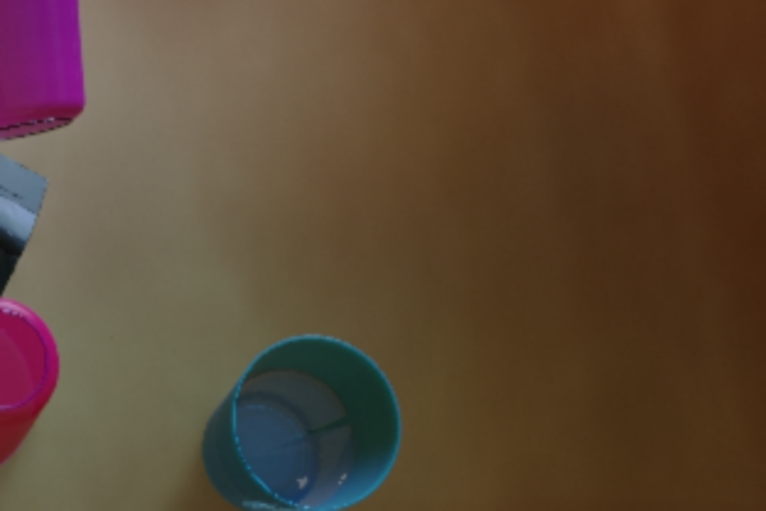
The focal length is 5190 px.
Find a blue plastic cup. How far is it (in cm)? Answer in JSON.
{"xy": [254, 453], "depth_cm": 231.2}
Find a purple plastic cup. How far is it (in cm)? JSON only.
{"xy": [33, 67], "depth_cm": 212.2}
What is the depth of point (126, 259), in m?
2.360
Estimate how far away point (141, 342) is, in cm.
235.3
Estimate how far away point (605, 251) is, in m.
2.422
